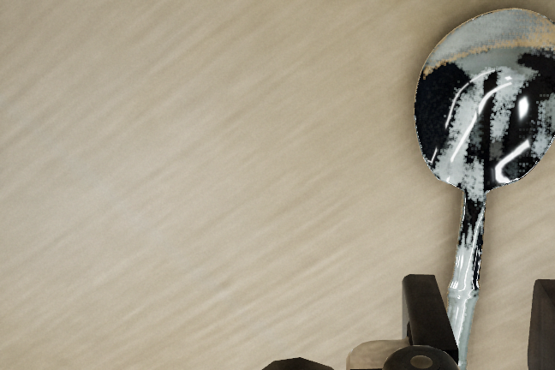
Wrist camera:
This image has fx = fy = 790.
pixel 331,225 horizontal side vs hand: left
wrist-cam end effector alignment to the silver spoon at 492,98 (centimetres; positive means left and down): [-0.5, -4.3]
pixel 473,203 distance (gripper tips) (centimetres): 3.3
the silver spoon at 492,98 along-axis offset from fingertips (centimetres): 2.7
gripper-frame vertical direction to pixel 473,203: up
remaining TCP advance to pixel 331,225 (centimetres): 3.6
